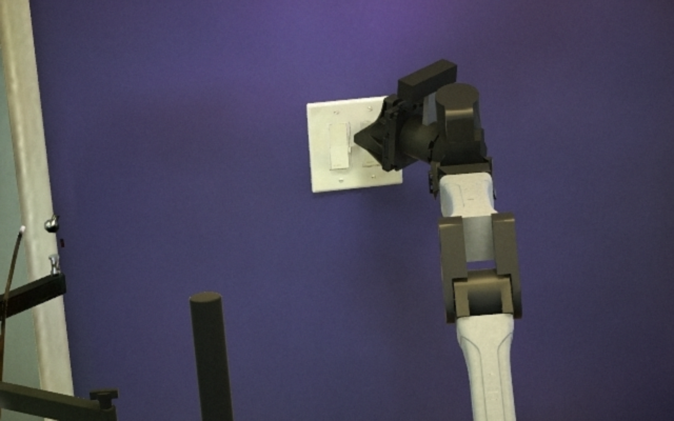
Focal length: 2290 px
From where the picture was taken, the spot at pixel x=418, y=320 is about 3.22m away.
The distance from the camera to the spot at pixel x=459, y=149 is 2.94m.
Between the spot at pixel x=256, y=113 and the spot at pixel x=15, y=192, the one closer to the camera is the spot at pixel x=256, y=113.
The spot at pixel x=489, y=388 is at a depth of 2.64m.
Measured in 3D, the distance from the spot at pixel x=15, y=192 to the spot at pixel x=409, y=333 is 1.75m.
